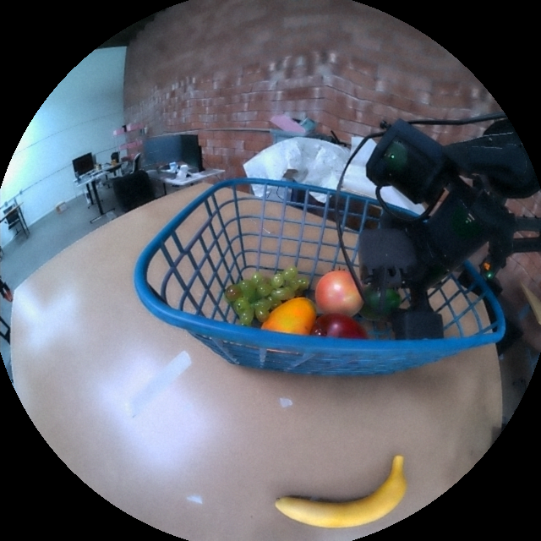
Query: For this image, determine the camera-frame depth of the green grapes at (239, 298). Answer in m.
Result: Approx. 0.235 m.
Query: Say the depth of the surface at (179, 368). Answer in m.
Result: Approx. 0.216 m.
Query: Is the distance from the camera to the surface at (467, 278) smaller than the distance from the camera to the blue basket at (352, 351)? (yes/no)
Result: No.
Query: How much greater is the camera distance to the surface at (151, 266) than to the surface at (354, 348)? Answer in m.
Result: Approx. 0.280 m.
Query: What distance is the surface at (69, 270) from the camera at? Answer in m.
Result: Approx. 0.316 m.
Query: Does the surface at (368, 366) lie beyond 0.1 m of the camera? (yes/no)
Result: Yes.
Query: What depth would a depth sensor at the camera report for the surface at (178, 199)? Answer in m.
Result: Approx. 0.632 m.
